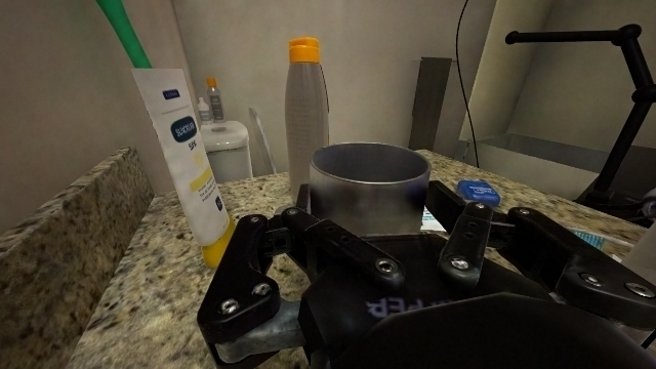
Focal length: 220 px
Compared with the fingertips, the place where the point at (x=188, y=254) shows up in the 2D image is lower.
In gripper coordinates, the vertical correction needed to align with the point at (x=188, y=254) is 8.1 centimetres down.
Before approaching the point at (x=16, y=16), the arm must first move 26.8 centimetres to the left and 12.1 centimetres up.
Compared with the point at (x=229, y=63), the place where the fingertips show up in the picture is lower.
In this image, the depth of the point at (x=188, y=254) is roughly 21.7 centimetres.
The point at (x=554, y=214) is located 28.5 centimetres from the end effector's fingertips.
